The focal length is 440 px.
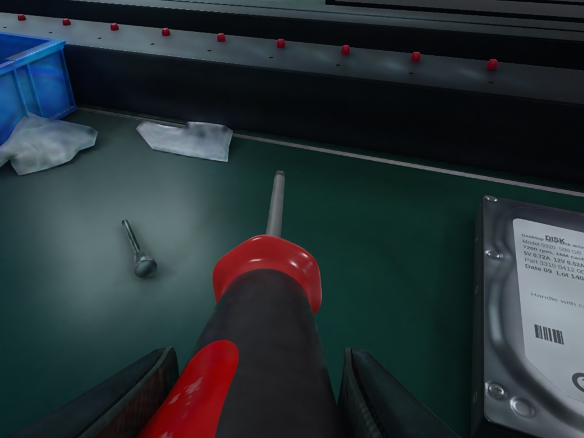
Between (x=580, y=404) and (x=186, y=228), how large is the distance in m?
0.201

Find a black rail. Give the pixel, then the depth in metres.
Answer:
[345,88], 0.309 metres

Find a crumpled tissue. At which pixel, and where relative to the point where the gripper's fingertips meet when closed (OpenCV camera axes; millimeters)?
(41,147), offset (-173, -80, 239)

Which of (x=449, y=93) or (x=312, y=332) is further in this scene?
(x=449, y=93)

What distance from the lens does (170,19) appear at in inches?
18.30

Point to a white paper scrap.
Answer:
(187,141)

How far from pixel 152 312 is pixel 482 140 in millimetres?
235

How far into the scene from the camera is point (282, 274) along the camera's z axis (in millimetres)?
96

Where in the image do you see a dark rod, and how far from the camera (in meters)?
(147, 268), 0.222 meters

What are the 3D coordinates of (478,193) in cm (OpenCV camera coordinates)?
(12.1, -1.7, 28.6)

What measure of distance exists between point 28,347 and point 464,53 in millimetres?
394

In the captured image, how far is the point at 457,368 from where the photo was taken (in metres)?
0.184

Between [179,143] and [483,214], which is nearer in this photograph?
[483,214]

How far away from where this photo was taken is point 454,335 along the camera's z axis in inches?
7.76

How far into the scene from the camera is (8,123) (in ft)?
1.081

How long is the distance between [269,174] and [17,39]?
0.251 metres

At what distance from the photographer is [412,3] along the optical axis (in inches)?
19.12

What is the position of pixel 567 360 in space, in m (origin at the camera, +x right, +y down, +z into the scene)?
(0.102, 0.052, 0.163)

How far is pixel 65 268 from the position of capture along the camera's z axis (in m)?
0.231

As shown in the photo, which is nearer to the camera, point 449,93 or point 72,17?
point 449,93

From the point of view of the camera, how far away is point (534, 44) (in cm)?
37.4
